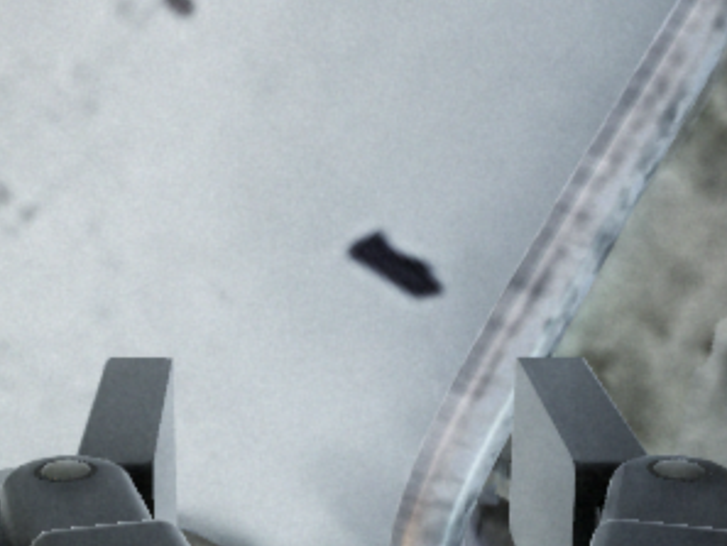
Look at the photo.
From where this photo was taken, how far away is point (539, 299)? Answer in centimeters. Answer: 24.8 cm.
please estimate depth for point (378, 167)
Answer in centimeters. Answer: 30.8 cm.
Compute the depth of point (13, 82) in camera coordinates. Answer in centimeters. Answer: 30.0 cm.
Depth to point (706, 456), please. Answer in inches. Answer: 12.7 in.
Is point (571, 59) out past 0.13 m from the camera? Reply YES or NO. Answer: YES.
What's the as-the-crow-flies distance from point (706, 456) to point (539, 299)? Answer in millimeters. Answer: 92 mm.
